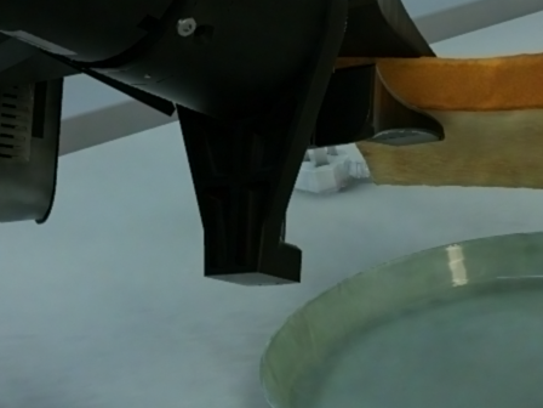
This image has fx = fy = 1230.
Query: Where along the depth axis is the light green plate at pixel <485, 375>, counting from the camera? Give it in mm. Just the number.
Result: 449
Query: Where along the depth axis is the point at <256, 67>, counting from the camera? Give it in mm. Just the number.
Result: 322
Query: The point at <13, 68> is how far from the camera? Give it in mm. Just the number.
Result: 335
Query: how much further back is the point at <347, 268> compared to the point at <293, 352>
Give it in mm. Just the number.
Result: 110
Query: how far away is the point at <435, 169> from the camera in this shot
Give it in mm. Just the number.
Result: 474
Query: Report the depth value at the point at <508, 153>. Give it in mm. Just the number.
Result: 443
